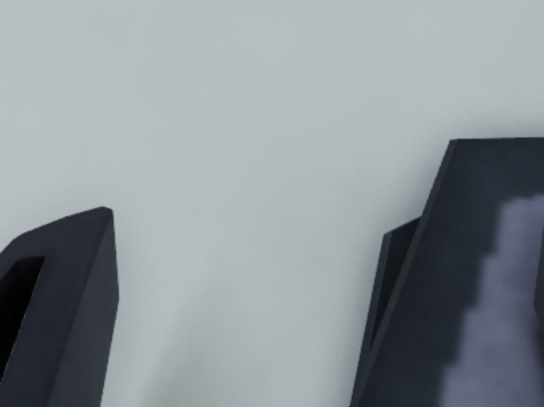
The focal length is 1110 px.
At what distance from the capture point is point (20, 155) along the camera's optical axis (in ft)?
0.441

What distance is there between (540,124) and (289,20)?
0.112 ft

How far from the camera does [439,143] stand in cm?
12.4

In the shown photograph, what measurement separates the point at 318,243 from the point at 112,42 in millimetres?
41

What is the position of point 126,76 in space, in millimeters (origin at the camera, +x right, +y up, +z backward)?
(-18, 16, -137)

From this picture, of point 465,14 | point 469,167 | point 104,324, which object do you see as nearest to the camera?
point 104,324

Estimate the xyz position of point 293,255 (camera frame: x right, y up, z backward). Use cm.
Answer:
(0.2, -0.6, -12.1)

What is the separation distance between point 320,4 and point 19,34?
0.040 metres

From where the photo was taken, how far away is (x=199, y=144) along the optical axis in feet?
0.427

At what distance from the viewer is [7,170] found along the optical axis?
5.26 inches

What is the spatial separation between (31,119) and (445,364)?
6.3 cm

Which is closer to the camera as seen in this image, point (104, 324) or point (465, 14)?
point (104, 324)

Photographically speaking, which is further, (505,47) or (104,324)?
(505,47)

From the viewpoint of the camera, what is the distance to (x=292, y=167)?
12.6cm

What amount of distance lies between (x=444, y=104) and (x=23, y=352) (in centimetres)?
7.0

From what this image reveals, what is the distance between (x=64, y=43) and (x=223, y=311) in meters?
0.045

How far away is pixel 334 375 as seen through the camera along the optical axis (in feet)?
0.370

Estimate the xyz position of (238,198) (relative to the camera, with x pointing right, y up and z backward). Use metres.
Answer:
(-0.004, 0.001, -0.126)

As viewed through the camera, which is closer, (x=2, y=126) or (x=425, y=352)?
(x=425, y=352)

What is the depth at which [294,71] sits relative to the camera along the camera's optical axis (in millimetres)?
133

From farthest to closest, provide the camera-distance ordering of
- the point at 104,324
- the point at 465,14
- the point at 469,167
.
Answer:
the point at 465,14
the point at 469,167
the point at 104,324

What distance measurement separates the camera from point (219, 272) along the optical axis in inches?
4.77

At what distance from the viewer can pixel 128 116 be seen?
134 millimetres
